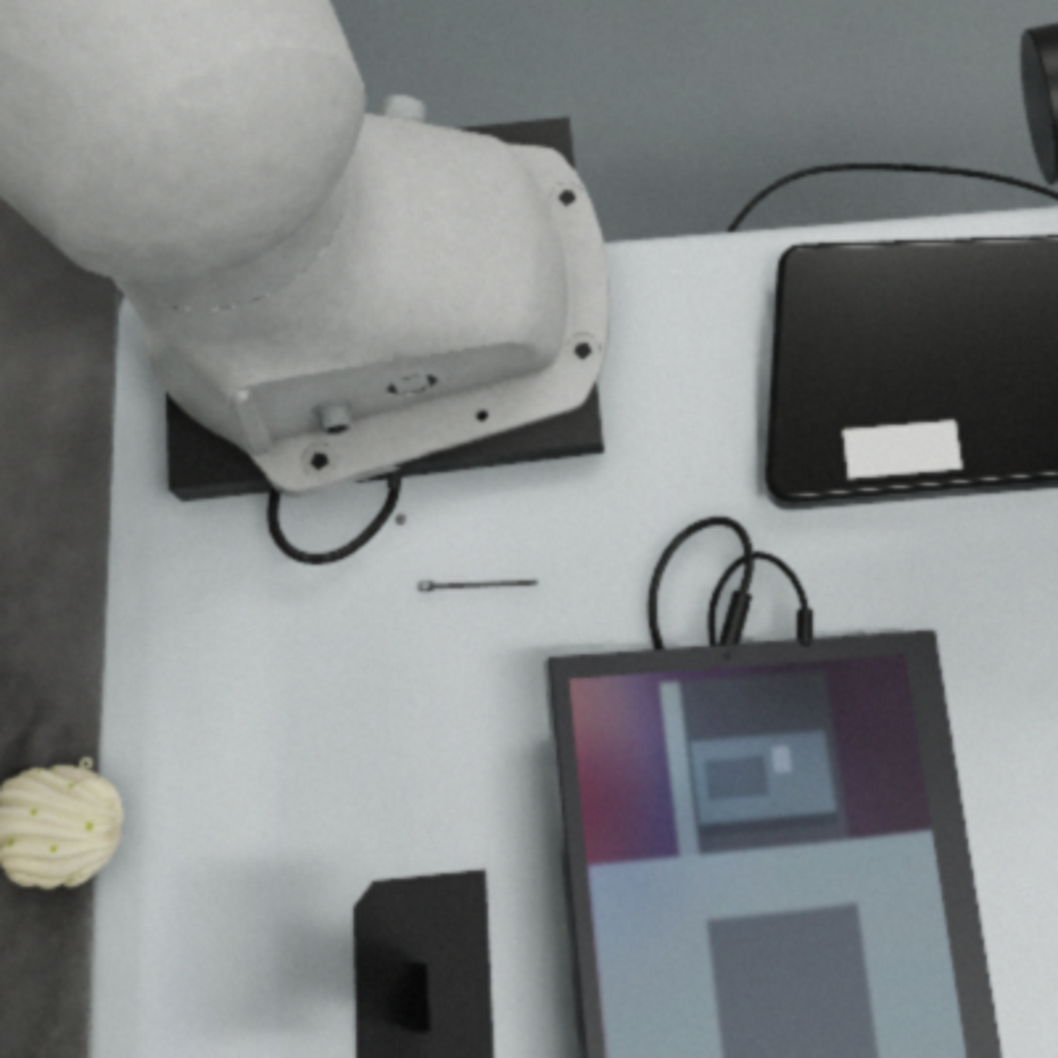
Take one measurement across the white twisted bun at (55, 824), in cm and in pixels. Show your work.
Real span ≈ 5.3 cm
Edge pixels: (43, 768), (68, 886)
Apparent span = √((68 − 43)² + (886 − 768)²) = 121 px
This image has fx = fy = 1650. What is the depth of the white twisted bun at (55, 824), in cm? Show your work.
Distance = focal length × real span ÷ apparent span = 1650 × 5.3 ÷ 121 = 72.3 cm
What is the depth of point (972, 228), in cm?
81.2
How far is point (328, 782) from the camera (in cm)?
74.6
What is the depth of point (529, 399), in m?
0.773
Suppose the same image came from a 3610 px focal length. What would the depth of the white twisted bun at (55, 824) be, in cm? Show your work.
Distance = focal length × real span ÷ apparent span = 3610 × 5.3 ÷ 121 = 158.1 cm
